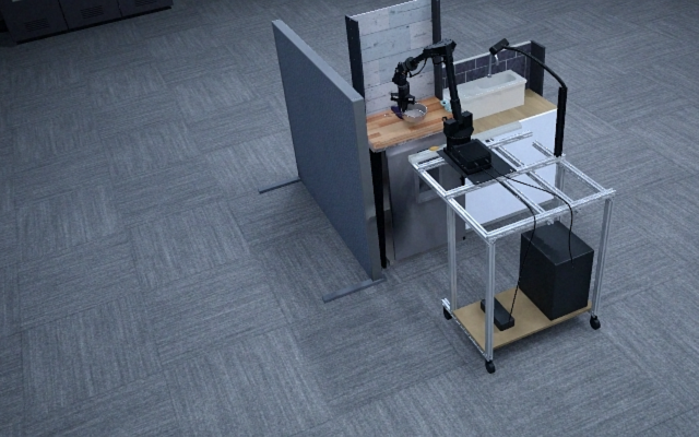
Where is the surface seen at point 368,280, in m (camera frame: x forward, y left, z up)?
(2.896, -0.078, -0.253)

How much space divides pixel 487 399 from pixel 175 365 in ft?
3.782

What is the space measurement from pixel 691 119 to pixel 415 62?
195.5 centimetres

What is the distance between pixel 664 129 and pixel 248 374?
246.4 centimetres

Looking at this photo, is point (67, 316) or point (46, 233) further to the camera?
point (46, 233)

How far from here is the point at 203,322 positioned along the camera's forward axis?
9.256 ft

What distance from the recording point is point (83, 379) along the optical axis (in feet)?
8.665

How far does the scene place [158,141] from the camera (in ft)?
13.432

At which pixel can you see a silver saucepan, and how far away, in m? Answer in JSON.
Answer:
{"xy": [410, 116], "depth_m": 2.627}

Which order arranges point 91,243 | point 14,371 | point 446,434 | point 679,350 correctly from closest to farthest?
point 446,434 → point 679,350 → point 14,371 → point 91,243

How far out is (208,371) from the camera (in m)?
2.606

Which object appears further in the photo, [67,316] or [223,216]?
[223,216]

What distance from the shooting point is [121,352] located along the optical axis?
2736 mm

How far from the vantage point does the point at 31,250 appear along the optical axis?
334.8 centimetres

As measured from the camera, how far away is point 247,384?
8.330ft

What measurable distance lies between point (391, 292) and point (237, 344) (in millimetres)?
643

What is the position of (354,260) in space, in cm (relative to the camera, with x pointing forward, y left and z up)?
(303.6, -2.1, -18.1)

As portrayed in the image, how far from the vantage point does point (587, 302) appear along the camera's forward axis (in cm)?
253.1
